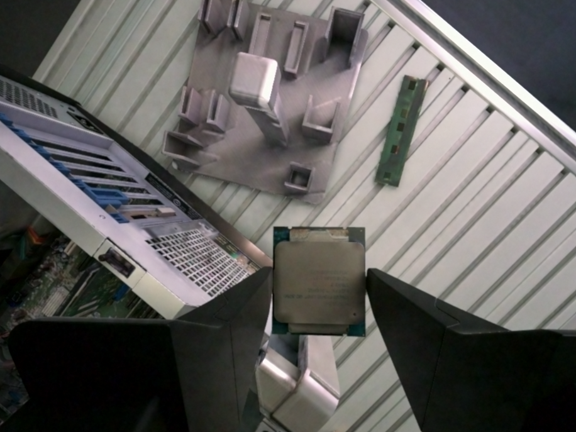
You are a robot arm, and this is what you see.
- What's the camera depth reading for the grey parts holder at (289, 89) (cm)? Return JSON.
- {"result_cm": 29.5}
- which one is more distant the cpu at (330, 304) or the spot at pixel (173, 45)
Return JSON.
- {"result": "spot at pixel (173, 45)"}
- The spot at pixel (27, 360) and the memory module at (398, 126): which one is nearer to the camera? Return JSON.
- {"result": "spot at pixel (27, 360)"}
